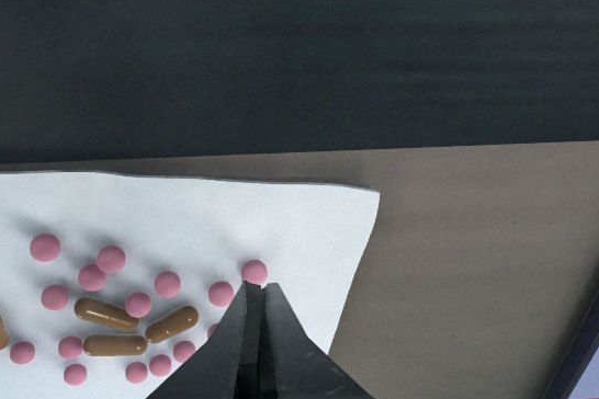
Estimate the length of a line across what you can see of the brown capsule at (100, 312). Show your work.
True size ≈ 2.1 cm
Opposite edges: (74, 304), (138, 324)
Apparent size = √((138 - 74)² + (324 - 304)²) = 67 px
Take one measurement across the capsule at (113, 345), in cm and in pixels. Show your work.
True size ≈ 2.1 cm
Opposite edges: (82, 345), (147, 345)
Apparent size = 147 - 82 = 65 px
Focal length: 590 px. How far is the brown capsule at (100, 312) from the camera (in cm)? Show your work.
Depth = focal length · true size / apparent size = 590 · 2.1 / 67 = 18.5 cm
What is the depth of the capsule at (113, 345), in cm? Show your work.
Depth = focal length · true size / apparent size = 590 · 2.1 / 65 = 19.1 cm
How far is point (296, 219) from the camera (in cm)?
16.3
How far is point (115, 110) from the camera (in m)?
0.138
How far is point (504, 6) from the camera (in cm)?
12.5
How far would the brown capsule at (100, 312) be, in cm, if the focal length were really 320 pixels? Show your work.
Depth = focal length · true size / apparent size = 320 · 2.1 / 67 = 10.0 cm
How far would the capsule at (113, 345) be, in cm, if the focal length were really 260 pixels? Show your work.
Depth = focal length · true size / apparent size = 260 · 2.1 / 65 = 8.4 cm
